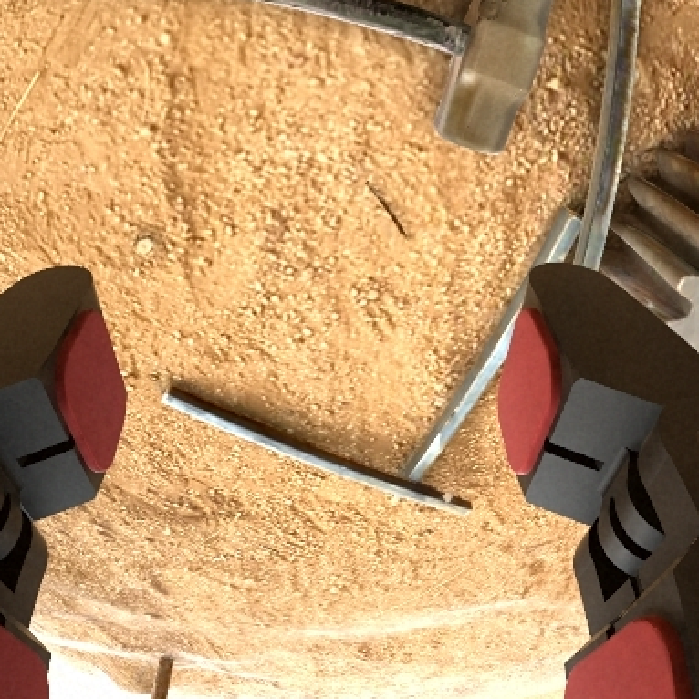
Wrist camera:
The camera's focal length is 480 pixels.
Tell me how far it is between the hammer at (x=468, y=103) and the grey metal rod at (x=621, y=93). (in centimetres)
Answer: That's roughly 8.8 centimetres.
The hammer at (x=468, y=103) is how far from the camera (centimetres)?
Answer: About 18.0 centimetres from the camera.
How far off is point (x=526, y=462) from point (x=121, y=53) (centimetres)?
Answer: Straight line: 24.5 centimetres.
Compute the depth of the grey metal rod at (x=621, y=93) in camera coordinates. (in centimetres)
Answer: I'd estimate 18.8 centimetres.
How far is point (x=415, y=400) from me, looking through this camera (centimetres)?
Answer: It's roughly 32.6 centimetres from the lens.
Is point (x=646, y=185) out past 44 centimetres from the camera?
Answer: no
